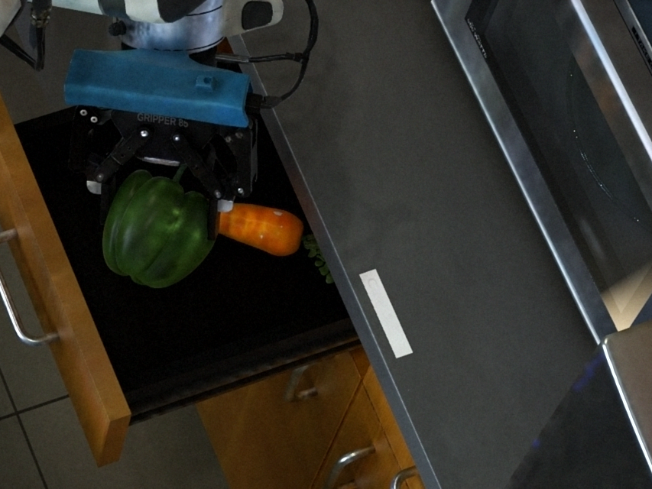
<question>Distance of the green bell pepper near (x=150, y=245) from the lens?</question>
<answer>7.6 feet</answer>
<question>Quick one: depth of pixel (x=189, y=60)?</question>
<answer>7.4 feet</answer>
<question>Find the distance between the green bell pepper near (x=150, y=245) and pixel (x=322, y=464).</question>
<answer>1.5 feet</answer>
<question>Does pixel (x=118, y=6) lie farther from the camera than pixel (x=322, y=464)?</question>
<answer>No</answer>
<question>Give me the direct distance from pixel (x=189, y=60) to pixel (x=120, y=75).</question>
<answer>0.2 feet</answer>
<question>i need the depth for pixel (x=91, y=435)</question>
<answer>8.0 feet</answer>
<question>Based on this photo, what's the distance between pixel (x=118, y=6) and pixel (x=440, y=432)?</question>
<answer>1.4 feet</answer>
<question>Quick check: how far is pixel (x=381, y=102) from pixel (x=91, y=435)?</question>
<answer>1.2 feet</answer>
